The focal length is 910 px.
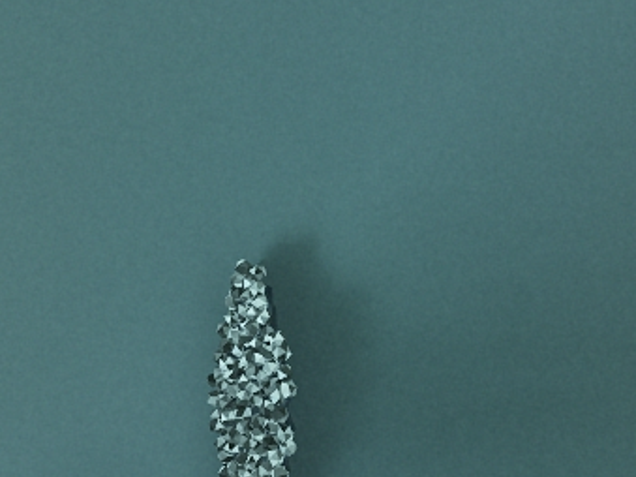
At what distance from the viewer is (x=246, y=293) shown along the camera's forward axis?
5.25 inches

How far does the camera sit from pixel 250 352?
0.133m

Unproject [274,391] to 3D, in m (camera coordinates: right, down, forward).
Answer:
(-0.006, 0.021, 0.127)

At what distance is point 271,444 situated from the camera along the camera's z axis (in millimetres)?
126

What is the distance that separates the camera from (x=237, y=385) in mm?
134

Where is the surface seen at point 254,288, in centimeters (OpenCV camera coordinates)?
(-0.9, 0.7, 13.2)

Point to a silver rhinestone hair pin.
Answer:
[248,466]

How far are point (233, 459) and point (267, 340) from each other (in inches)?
0.74

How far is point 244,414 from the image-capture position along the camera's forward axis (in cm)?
13.1

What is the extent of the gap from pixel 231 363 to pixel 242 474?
0.016 meters

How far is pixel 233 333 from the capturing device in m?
0.134

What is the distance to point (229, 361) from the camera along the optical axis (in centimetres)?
13.5

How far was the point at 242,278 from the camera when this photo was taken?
0.442ft
